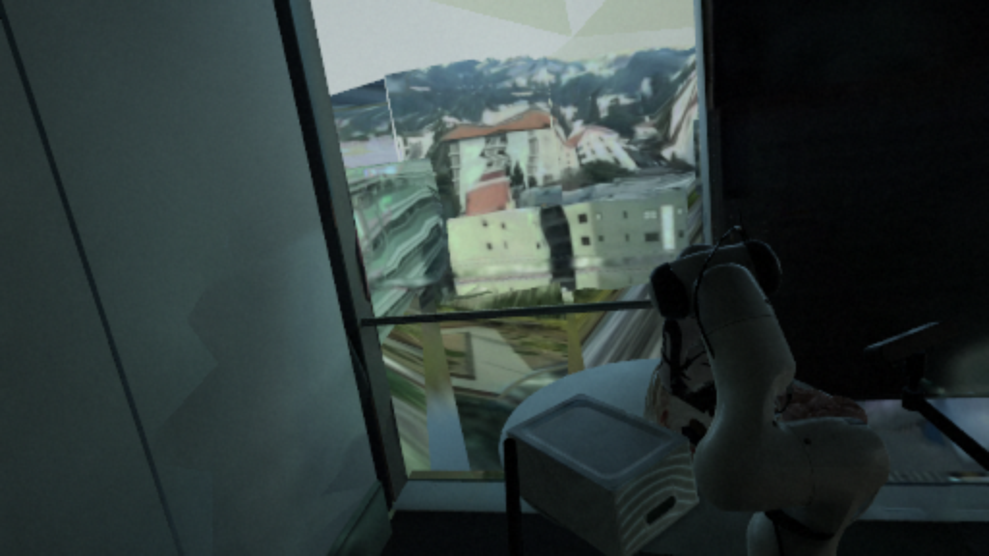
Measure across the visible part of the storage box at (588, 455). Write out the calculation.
Actual size ≈ 40.5 cm
Edges: (533, 417), (679, 519)
Size in the image = √((679 - 533)² + (519 - 417)²) = 178 px
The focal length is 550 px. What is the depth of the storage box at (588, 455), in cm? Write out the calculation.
Depth = focal length · actual size / size in the image = 550 · 40.5 / 178 = 125.1 cm
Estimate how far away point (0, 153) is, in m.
1.034
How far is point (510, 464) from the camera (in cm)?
85.8
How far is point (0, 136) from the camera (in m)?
1.037
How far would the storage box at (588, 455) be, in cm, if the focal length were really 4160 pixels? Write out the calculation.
Depth = focal length · actual size / size in the image = 4160 · 40.5 / 178 = 946.5 cm
